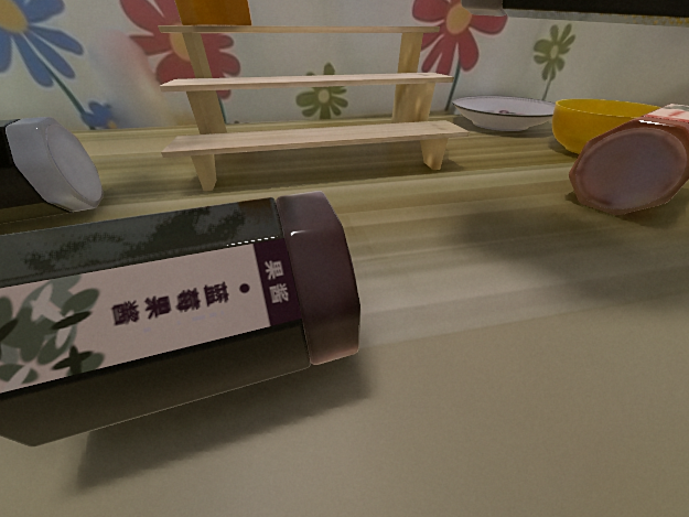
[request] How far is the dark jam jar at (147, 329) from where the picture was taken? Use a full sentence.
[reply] The picture puts the dark jam jar at (147, 329) at a depth of 2.9 in.
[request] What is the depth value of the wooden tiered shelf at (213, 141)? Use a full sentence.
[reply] The camera depth at the wooden tiered shelf at (213, 141) is 10.5 in.
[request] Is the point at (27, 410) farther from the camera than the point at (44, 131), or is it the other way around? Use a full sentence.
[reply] When the point at (27, 410) and the point at (44, 131) are compared by camera distance, the farther is the point at (44, 131).
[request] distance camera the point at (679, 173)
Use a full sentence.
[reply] The point at (679, 173) lies at roughly 7.6 in from the camera.
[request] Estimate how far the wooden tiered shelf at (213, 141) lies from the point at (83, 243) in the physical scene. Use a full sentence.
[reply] The vector from the point at (83, 243) to the wooden tiered shelf at (213, 141) has a length of 8.6 in.
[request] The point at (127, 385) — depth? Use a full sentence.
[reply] The range from the camera to the point at (127, 385) is 3.0 in.
